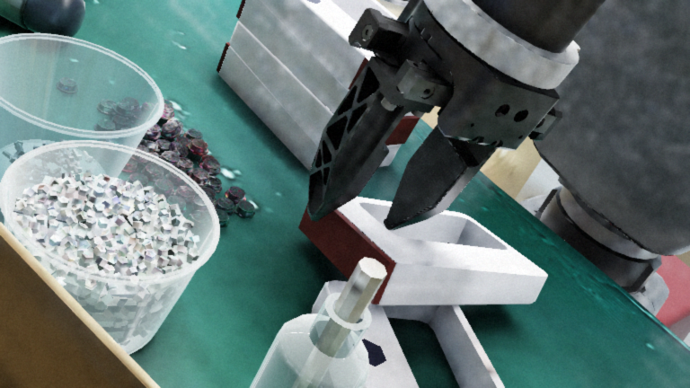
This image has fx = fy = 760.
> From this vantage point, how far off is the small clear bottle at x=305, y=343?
Approximately 22.3 centimeters.
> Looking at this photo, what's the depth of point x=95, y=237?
Estimated at 24.6 centimeters.
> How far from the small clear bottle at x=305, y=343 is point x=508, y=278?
Straight line: 14.7 centimeters.
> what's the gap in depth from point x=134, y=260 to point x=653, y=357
Just about 15.5 centimeters.
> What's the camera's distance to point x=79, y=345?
Close to 18.0 centimeters.
